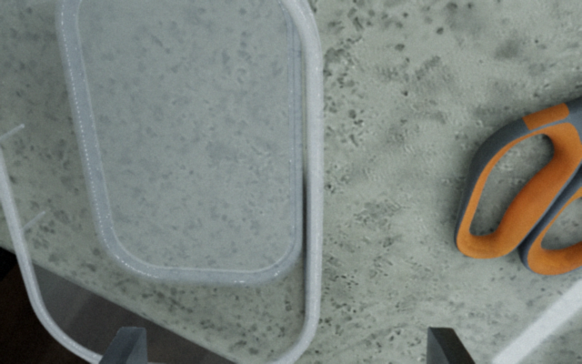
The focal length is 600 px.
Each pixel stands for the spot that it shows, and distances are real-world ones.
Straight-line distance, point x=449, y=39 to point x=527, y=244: 100 millimeters.
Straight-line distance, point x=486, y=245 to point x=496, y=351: 79 millimeters.
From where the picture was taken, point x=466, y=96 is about 262 millimeters away.
